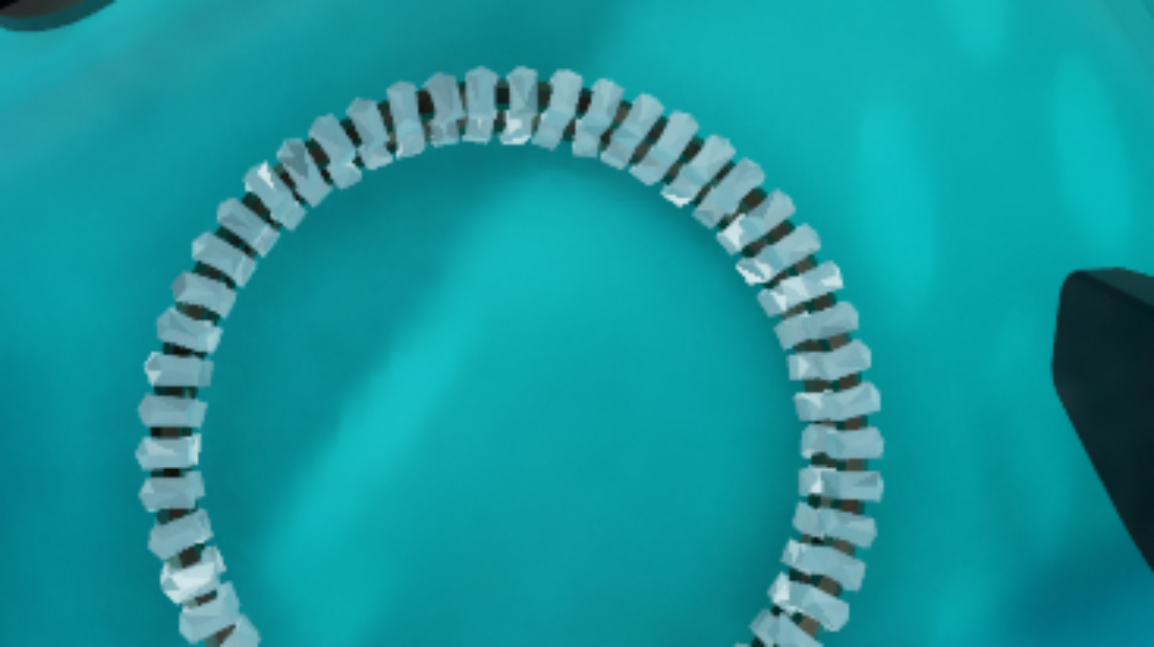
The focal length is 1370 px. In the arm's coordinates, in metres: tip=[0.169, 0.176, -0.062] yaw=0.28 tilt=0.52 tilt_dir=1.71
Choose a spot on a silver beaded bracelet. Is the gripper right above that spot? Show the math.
Silver beaded bracelet: at (837, 369)
Where the gripper would land: (492, 368)
Gap right in the image ≈ 0.029 m
Gap up in the image ≈ -0.002 m
Image right, in the arm's axes = (cos(yaw), sin(yaw)) = (cos(0.28), sin(0.28)) = (0.961, 0.276)
Image up, in the arm's axes = (-sin(yaw), cos(yaw)) = (-0.276, 0.961)
Move = gap right × image right + gap up × image up = 0.029 × (0.961, 0.276) + (-0.002) × (-0.276, 0.961) = (0.028, 0.006) m
New position = tip + move = (0.169, 0.176) + (0.028, 0.006) = (0.197, 0.182) m
Distance to move = √(0.028² + 0.006²) = 0.029 m
Lined up (within 0.02 m)? 0.029 ≥ 0.02, so no
